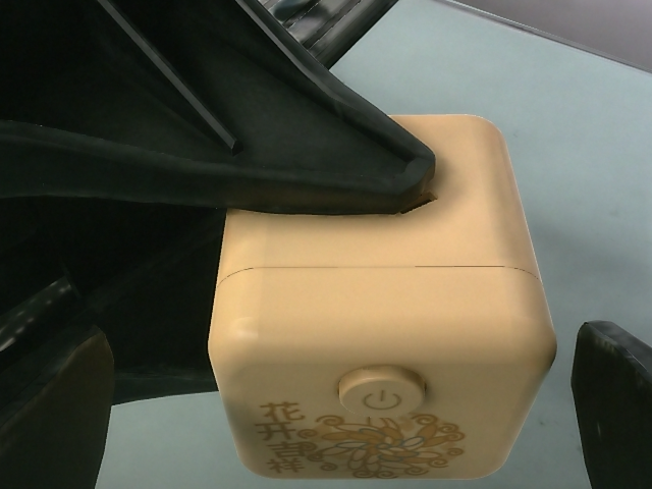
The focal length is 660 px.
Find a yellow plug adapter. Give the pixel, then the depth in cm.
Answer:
(388, 354), 10.2 cm

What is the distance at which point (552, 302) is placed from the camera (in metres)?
0.390

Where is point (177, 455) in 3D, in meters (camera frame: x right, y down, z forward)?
(-0.072, 0.103, 0.322)

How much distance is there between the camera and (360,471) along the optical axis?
0.447ft

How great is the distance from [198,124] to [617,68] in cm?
51.0

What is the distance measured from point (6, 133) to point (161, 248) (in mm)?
90

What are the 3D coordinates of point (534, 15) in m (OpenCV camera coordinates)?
(0.198, -0.217, 0.627)

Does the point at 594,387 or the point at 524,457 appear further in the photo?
the point at 524,457

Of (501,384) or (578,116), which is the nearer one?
(501,384)

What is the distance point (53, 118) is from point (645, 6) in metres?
0.580

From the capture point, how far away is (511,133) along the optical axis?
48.5cm

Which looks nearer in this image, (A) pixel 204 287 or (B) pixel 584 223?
(A) pixel 204 287

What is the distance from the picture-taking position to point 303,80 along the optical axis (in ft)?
0.420

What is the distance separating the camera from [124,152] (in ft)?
0.361

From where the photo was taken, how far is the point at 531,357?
0.336 feet

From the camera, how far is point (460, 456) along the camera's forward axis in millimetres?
130

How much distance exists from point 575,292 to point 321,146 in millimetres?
315

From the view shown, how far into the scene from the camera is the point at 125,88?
13.2 cm
